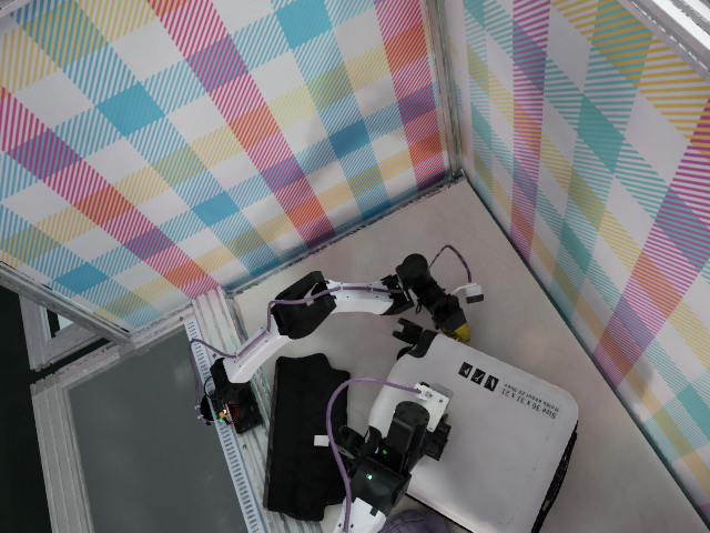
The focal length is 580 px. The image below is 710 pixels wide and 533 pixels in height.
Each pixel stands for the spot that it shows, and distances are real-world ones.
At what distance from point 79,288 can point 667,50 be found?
4.179 ft

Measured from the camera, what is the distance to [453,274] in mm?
1455

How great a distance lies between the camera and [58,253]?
1.246 m

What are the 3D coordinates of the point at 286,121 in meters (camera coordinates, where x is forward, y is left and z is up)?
(1.212, 0.143, 0.304)

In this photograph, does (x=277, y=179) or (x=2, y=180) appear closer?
(x=2, y=180)

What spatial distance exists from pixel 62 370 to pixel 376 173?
1.022 m

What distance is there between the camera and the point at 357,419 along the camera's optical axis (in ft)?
4.453

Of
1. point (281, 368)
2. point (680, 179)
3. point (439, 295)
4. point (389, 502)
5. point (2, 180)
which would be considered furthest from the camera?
point (281, 368)

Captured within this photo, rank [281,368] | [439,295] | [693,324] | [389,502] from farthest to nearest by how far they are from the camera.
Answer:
[281,368] > [439,295] > [389,502] > [693,324]

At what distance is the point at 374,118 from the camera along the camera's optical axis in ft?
4.320

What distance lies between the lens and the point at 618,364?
3.897 ft

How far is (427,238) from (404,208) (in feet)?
0.503

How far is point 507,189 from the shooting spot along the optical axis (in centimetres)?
131.4

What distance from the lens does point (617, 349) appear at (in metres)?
1.152

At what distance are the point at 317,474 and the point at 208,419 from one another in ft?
1.169

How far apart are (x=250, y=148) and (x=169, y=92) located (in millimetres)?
230

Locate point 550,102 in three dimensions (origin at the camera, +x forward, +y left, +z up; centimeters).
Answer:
(88.6, -30.0, 25.1)

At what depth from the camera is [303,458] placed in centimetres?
133.0

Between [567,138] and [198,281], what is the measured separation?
40.18 inches

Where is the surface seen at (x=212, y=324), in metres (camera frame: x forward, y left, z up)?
(1.557, 0.384, -0.157)

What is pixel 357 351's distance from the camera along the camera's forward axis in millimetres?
1428

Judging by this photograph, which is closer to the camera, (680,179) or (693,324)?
(680,179)

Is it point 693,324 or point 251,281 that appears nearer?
point 693,324
